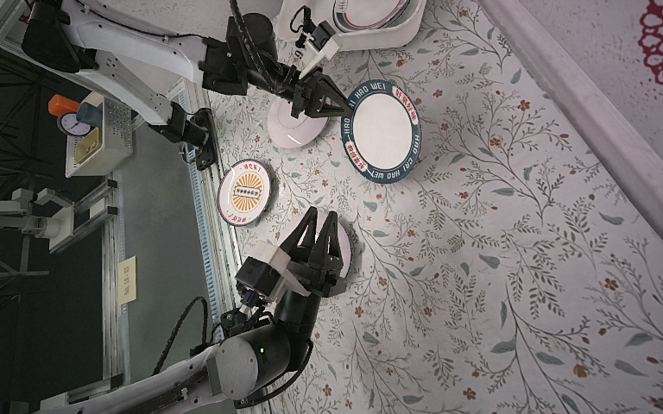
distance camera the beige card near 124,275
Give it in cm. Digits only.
81.8
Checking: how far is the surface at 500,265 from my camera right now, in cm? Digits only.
40.7
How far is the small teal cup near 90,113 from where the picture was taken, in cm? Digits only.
86.9
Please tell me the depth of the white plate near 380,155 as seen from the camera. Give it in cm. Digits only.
47.1
